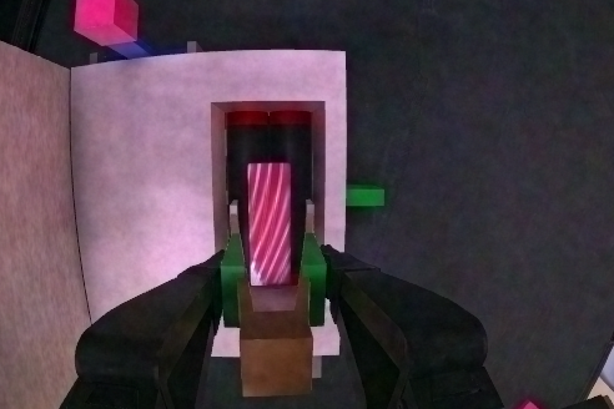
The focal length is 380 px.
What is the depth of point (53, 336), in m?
0.16
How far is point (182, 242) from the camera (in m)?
0.20
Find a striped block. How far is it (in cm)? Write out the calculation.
Position in the image: (273, 236)
Opposite edges: (268, 162), (268, 285)
Size in the image = 285 - 162 = 123 px
Physical size ≈ 7.8 cm
Distance from the camera = focal length * physical size / size in the image = 380 * 7.8 / 123 = 24.1 cm
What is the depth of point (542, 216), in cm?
31.5
